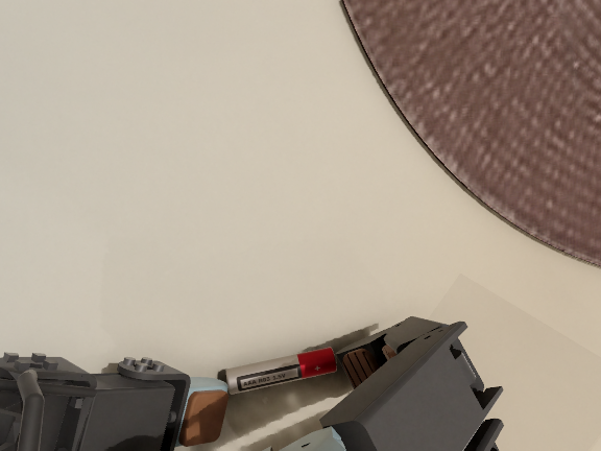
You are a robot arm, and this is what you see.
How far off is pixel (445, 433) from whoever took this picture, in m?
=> 0.098 m from the camera.
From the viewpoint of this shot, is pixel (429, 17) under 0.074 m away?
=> No.
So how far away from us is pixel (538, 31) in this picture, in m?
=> I'd estimate 0.184 m.
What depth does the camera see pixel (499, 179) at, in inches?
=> I'd estimate 7.5 in.
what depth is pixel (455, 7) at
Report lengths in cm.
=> It's about 17.9 cm away.
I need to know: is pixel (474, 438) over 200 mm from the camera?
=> No.
